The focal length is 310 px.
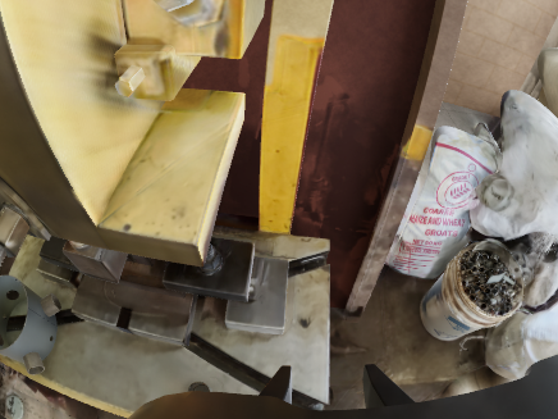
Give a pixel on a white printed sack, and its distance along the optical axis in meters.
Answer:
[415, 254], 1.014 meters

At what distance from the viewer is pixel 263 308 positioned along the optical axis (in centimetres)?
36.3

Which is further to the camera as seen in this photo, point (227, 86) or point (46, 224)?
point (227, 86)

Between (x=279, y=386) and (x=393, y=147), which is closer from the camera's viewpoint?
(x=279, y=386)

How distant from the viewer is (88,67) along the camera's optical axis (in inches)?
4.03

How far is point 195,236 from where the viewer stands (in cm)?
13.5

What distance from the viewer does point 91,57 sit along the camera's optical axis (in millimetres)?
102

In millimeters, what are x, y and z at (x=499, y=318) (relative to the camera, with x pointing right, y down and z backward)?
(667, 351, -748)

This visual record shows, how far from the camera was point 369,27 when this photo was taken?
581 mm

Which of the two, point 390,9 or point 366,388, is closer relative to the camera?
point 366,388

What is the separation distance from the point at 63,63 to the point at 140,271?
31.5cm

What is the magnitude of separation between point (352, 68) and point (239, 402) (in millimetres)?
729

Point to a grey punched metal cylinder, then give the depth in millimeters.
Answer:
[39,327], 295 millimeters

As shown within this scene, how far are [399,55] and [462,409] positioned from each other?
0.737 metres

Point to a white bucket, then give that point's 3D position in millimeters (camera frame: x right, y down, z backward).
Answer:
[454,319], at (584, 384, -891)

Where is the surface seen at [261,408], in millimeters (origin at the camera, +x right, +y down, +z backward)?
(-1, 13, -17)

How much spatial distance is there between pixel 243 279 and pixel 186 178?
0.691 feet

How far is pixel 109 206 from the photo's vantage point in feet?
0.458

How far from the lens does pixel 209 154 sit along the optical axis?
0.166 m

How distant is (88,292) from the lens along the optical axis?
0.352 meters
